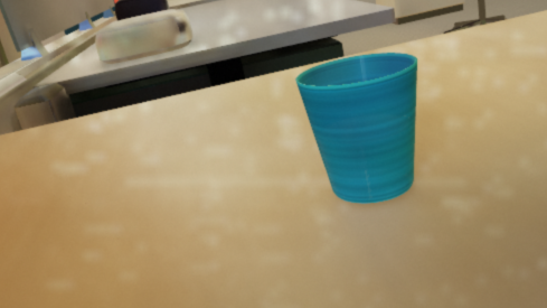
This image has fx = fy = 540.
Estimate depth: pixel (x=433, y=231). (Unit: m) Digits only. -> 0.305
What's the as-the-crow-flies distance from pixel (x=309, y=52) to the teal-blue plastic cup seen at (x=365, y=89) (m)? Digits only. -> 0.986
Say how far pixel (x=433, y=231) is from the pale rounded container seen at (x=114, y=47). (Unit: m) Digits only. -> 0.960
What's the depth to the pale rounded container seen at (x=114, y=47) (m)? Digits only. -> 1.125
